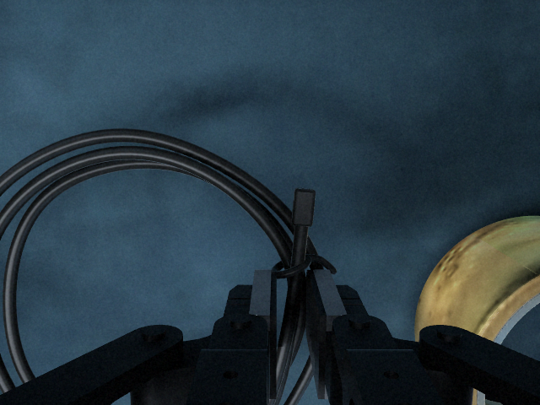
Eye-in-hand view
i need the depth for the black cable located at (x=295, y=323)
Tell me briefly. Close to 15.2 cm.
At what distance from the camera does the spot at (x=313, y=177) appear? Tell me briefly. Roughly 20.3 cm.
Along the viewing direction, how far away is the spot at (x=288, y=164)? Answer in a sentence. That's 20.2 cm.
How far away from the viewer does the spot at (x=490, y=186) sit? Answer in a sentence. I'd say 20.5 cm.
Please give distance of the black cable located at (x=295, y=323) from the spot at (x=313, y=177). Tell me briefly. Approximately 6.9 cm.
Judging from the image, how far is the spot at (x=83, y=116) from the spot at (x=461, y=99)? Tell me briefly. ~14.5 cm
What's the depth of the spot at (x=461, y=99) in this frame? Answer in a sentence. The depth is 19.8 cm.
